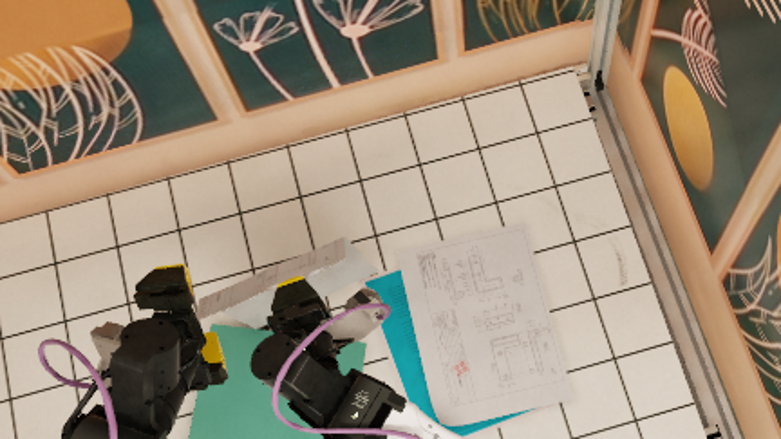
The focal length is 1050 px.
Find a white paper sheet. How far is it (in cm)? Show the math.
Location: (463, 311)
Edges: (462, 236), (505, 415)
Size in pixels = √((505 - 462)² + (415 - 236)²) = 184 px
Physical size ≈ 29.4 cm
Depth = focal length × physical size / size in pixels = 1050 × 29.4 / 184 = 167.8 cm
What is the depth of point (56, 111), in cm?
146.8
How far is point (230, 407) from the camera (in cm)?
157.0
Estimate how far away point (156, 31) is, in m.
1.37
